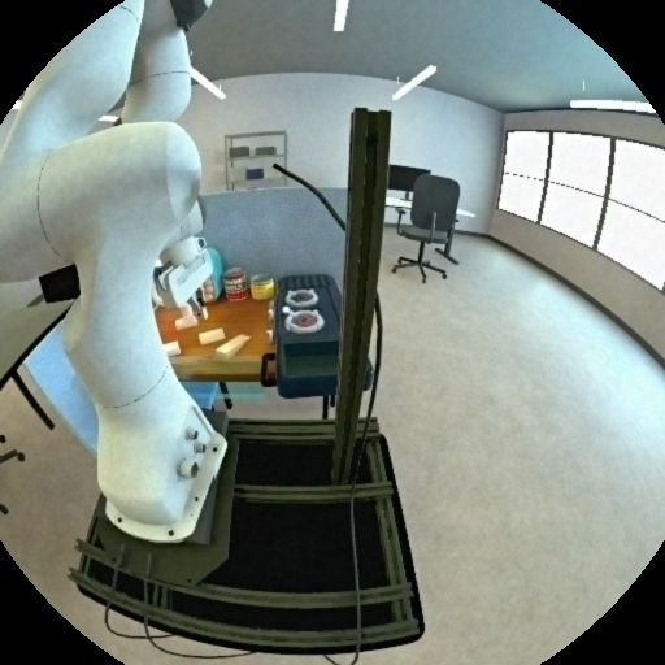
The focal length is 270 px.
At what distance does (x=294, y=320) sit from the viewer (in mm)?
600

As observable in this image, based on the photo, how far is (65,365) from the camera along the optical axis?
44.7cm

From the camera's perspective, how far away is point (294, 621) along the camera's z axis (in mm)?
187

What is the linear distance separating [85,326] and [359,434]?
0.382 meters

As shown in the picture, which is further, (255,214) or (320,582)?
(255,214)

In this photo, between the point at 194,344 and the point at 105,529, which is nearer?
the point at 105,529

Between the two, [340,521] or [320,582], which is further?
[340,521]

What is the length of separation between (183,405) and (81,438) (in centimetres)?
56.2

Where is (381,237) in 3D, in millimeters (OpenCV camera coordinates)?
(28, -56, 149)

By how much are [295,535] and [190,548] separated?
0.143 m

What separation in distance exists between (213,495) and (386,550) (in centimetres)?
23.0

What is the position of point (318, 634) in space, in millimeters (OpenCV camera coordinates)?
(-15, 321, 156)

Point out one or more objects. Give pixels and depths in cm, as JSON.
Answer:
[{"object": "yellow pineapple can", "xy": [263, 283], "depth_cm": 73.9}, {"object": "tomato sauce can", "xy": [230, 277], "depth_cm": 72.1}, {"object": "dark toy stove", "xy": [296, 365], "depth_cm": 52.0}]

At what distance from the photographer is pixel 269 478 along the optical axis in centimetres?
36.6

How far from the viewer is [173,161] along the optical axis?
0.139 m

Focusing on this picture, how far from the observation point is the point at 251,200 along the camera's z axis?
2.247 ft

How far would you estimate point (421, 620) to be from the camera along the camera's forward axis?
0.183 meters

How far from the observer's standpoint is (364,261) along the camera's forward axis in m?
0.163
